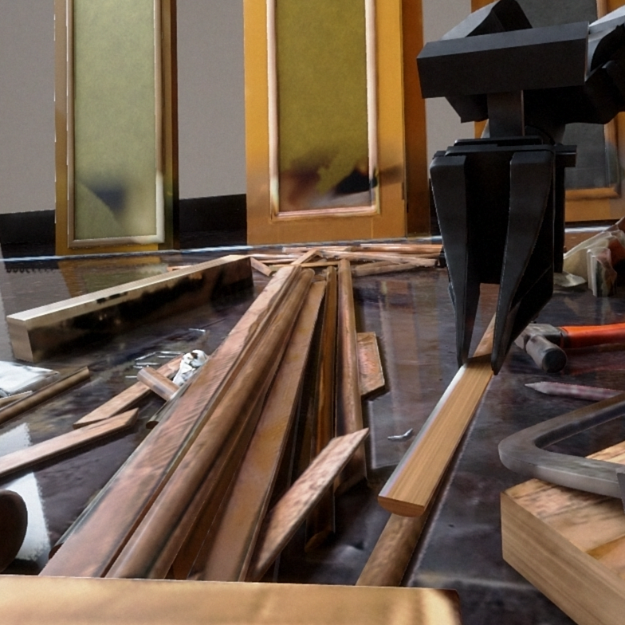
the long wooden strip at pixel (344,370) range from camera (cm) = 49.4
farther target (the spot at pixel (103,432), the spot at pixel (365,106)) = spot at pixel (365,106)
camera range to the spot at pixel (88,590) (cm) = 19.7
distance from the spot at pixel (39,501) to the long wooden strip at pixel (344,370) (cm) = 25.0
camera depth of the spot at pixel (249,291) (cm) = 88.7
